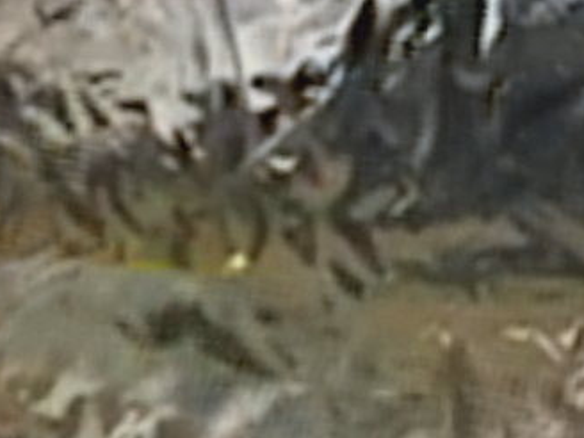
estimated depth of the surface at (2,61) - 322 mm
estimated depth of the surface at (289,298) - 316 mm
estimated depth of the surface at (412,250) - 317 mm
estimated depth of the surface at (216,6) - 323 mm
estimated depth of the surface at (397,196) - 318 mm
estimated depth of the surface at (186,426) - 314 mm
